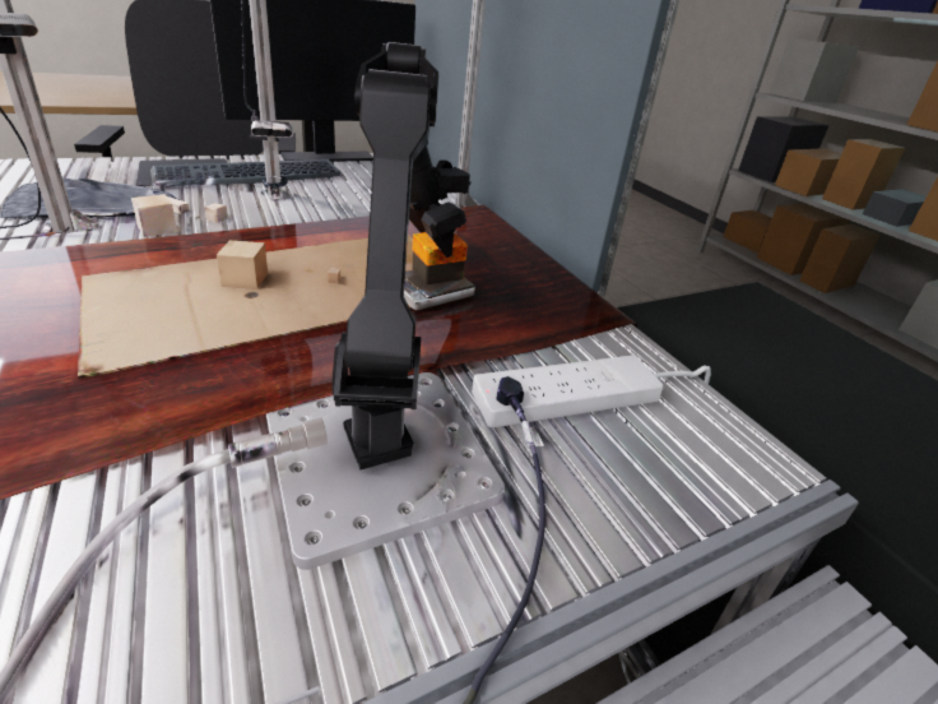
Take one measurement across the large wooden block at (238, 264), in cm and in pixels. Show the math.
Physical span ~ 8.1 cm
Endpoints: (217, 263), (267, 266)
Span in pixels = sqrt((267 - 217)**2 + (266 - 263)**2) = 50 px
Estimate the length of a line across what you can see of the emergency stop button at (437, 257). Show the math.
Physical span ~ 9.7 cm
Endpoints: (413, 257), (466, 259)
Span in pixels = sqrt((466 - 413)**2 + (259 - 257)**2) = 53 px
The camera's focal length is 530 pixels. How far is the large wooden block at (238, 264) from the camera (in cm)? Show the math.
Distance from the camera = focal length * physical span / span in pixels = 530 * 8.1 / 50 = 85.9 cm
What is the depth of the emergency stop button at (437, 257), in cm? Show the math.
Distance from the camera = focal length * physical span / span in pixels = 530 * 9.7 / 53 = 97.0 cm
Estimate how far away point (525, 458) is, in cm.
63.1
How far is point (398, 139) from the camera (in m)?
0.534
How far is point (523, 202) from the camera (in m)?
1.249
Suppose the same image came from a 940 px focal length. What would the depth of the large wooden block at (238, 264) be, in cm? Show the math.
Distance from the camera = focal length * physical span / span in pixels = 940 * 8.1 / 50 = 152.3 cm
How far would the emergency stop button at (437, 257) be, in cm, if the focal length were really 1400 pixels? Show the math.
Distance from the camera = focal length * physical span / span in pixels = 1400 * 9.7 / 53 = 256.2 cm
